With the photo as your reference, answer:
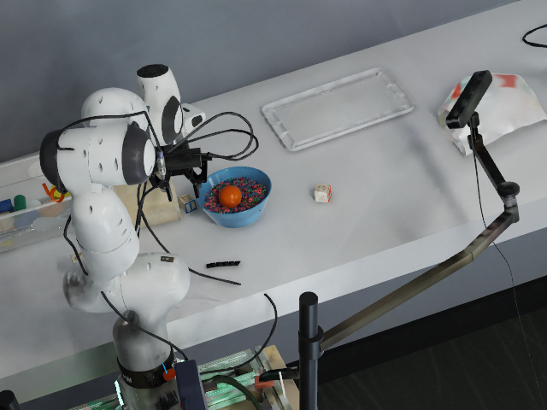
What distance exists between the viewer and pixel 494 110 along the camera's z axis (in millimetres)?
4118

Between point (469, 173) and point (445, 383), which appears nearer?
point (469, 173)

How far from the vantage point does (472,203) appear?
13.087ft

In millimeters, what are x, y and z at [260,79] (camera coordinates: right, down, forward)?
(-33, -316, 4488)

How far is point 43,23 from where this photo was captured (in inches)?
165.36

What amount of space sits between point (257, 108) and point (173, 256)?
3.152 feet

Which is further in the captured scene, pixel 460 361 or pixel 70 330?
pixel 460 361

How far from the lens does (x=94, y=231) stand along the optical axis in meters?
3.31

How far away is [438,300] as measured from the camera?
16.792 feet

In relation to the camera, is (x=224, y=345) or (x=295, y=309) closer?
(x=295, y=309)

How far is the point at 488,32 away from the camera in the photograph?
14.799ft

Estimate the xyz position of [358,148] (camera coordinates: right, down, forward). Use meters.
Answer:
(0.202, -0.135, 4.213)

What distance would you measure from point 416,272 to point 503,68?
0.85m

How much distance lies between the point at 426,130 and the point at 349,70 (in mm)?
339

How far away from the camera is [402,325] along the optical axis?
16.812 feet

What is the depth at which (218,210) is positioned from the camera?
403.5 centimetres

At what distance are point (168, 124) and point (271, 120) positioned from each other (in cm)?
71.3
